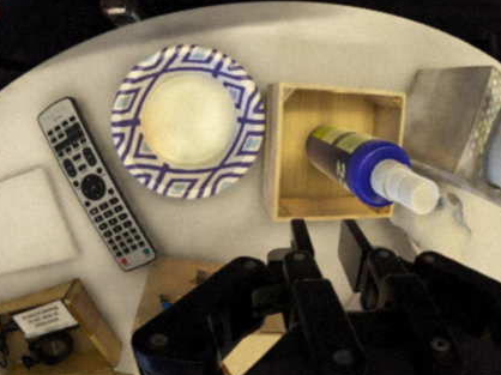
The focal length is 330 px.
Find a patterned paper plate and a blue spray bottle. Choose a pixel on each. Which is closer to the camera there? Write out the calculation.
Patterned paper plate: pixel (179, 106), depth ≈ 33.4 cm
Blue spray bottle: pixel (349, 150), depth ≈ 25.3 cm
Compare the depths: 25.3 < 33.4
Answer: blue spray bottle
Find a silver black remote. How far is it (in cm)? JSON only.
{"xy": [73, 158], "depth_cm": 31.2}
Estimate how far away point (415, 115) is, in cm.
34.0
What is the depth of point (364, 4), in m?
1.04
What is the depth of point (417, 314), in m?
0.08
